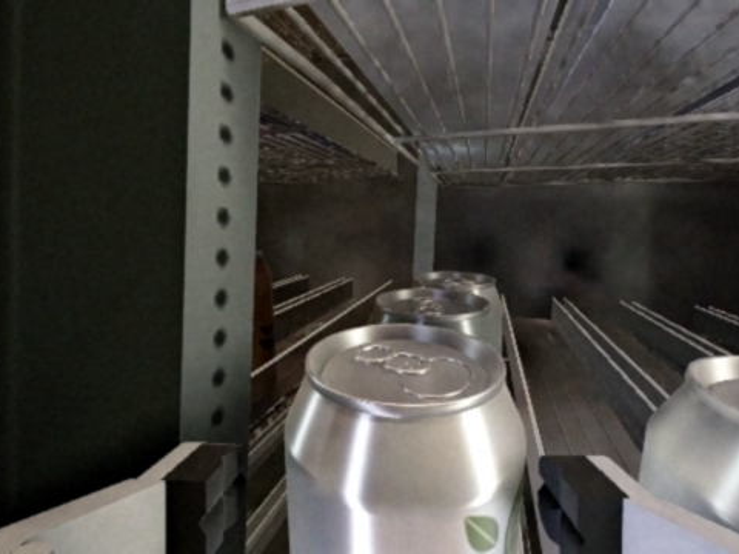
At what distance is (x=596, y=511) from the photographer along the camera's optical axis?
2.36 inches

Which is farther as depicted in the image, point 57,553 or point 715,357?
point 715,357

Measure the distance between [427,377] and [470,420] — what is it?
1.8cm

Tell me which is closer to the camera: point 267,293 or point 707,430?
point 707,430

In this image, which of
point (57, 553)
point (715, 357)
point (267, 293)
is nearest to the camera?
point (57, 553)

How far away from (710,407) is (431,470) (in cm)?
6.1

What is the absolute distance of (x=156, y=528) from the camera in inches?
2.60

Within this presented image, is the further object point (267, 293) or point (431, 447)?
point (267, 293)

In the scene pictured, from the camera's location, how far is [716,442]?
0.06 m

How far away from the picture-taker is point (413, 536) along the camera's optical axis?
0.06m

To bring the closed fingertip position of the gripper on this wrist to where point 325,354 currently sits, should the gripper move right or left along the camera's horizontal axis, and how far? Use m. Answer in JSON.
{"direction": "left", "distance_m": 0.018}

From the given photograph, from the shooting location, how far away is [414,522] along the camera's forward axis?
62 millimetres

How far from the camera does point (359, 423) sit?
0.222 ft

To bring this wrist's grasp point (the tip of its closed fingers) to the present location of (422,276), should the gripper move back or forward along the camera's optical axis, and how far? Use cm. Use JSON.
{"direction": "forward", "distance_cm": 14.9}

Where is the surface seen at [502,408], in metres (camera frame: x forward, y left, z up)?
(0.074, -0.032, -0.031)

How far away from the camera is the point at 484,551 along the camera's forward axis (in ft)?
0.22

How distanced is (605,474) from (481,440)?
0.03m

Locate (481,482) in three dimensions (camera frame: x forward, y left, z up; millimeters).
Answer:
(65, -23, -42)

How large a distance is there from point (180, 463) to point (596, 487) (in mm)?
87

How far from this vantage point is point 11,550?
5.0 centimetres

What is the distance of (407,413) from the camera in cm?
6.5

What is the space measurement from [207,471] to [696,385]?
11.0 centimetres

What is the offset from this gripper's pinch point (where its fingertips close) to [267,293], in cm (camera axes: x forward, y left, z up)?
(18.7, 8.7, 3.6)

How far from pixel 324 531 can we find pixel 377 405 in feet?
0.10

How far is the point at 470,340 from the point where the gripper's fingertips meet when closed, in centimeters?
4.5

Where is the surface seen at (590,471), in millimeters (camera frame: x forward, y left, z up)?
(68, -48, -42)

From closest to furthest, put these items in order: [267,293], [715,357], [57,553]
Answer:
[57,553]
[715,357]
[267,293]
